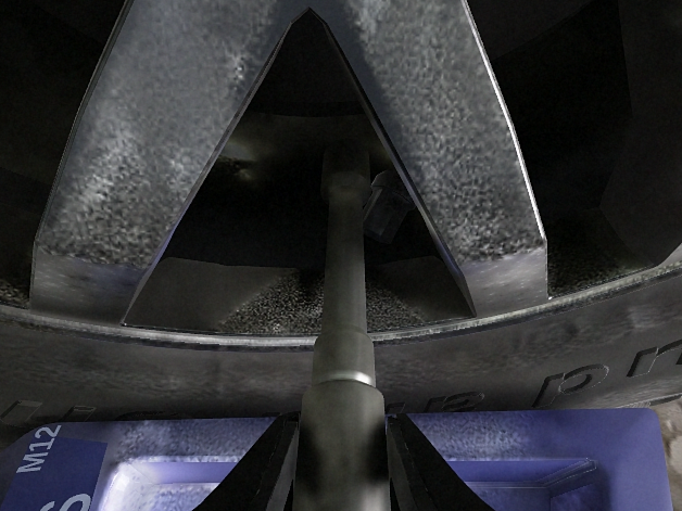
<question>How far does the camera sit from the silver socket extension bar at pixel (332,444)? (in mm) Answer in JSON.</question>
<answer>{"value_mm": 81}</answer>
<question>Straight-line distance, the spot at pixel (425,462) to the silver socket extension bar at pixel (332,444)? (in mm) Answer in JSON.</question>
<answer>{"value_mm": 21}</answer>
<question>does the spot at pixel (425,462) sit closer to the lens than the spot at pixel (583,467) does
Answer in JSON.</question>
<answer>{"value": true}</answer>
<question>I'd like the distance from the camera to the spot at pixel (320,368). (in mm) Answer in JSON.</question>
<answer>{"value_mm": 97}</answer>
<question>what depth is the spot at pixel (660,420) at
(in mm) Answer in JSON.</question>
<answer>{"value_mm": 312}</answer>
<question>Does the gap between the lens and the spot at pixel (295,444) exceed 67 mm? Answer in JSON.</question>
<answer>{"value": true}</answer>
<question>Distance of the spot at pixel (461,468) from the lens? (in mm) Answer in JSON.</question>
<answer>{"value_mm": 159}</answer>
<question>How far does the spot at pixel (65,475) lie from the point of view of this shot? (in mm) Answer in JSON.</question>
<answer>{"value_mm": 146}</answer>
